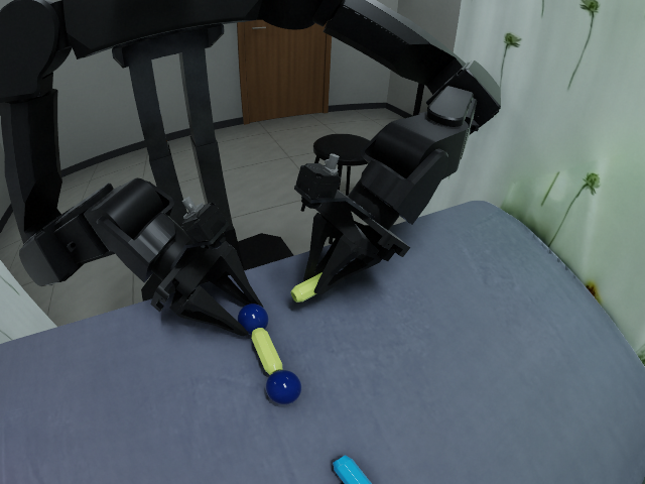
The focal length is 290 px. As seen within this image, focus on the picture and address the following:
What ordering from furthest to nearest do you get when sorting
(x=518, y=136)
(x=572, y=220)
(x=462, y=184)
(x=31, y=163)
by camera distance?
(x=462, y=184)
(x=518, y=136)
(x=572, y=220)
(x=31, y=163)

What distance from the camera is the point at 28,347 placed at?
233mm

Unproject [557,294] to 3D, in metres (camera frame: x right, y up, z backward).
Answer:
(0.384, -0.086, -0.348)

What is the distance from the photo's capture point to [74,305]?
107.4cm

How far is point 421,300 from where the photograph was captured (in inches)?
13.59

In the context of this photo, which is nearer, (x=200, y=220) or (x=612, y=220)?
(x=200, y=220)

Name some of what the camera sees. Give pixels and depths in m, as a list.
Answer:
- light blue stick [344, 463]: 0.192 m
- yellow stick [308, 287]: 0.306 m
- dark blue ball [285, 385]: 0.231 m

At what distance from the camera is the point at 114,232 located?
8.71 inches

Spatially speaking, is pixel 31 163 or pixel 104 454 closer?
pixel 104 454

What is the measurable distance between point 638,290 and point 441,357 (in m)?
0.382

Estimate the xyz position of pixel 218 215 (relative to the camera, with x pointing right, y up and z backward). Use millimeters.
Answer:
(-82, 21, -214)

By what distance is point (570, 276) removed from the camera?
0.376 meters

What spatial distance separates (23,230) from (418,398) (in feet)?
2.060

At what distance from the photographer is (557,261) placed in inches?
15.90

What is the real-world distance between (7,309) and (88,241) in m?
0.356

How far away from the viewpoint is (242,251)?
3.583ft

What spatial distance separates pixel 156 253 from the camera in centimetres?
23.7

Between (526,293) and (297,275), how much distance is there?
345 millimetres
